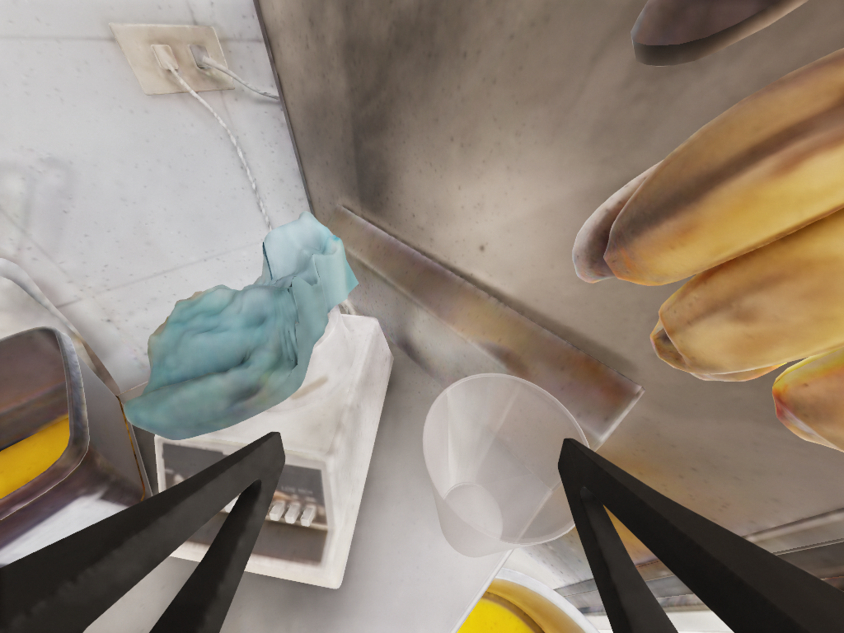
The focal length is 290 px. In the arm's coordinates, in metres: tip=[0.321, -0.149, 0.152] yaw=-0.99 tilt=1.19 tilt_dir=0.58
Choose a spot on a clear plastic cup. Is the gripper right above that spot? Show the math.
Clear plastic cup: at (493, 444)
Going straight down, the gripper lands at: (421, 553)
Error right in the image: about 0.059 m
Error up in the image: about 0.062 m
Image right, in the arm's axes = (cos(yaw), sin(yaw)) = (cos(-0.99), sin(-0.99)) = (0.549, -0.836)
Image up, in the arm's axes = (-sin(yaw), cos(yaw)) = (0.836, 0.549)
Move = error right * image right + error up * image up = 0.059 * (0.549, -0.836) + 0.062 * (0.836, 0.549) = (0.084, -0.015) m
New position = tip + move = (0.321, -0.149) + (0.084, -0.015) = (0.405, -0.164) m
Distance to move = sqrt(0.084^2 + (-0.015)^2) = 0.085 m
Lined up (within 0.02 m)? 0.085 >= 0.02, so no
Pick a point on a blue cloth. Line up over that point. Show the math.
Blue cloth: at (204, 339)
Going straight down, the gripper lands at: (421, 553)
Error right in the image: about -0.129 m
Error up in the image: about 0.069 m
Image right, in the arm's axes = (cos(yaw), sin(yaw)) = (cos(-0.99), sin(-0.99)) = (0.549, -0.836)
Image up, in the arm's axes = (-sin(yaw), cos(yaw)) = (0.836, 0.549)
Move = error right * image right + error up * image up = -0.129 * (0.549, -0.836) + 0.069 * (0.836, 0.549) = (-0.013, 0.146) m
New position = tip + move = (0.321, -0.149) + (-0.013, 0.146) = (0.308, -0.003) m
Distance to move = sqrt((-0.013)^2 + 0.146^2) = 0.147 m
Lined up before the move (within 0.02 m)? 0.147 >= 0.02, so no
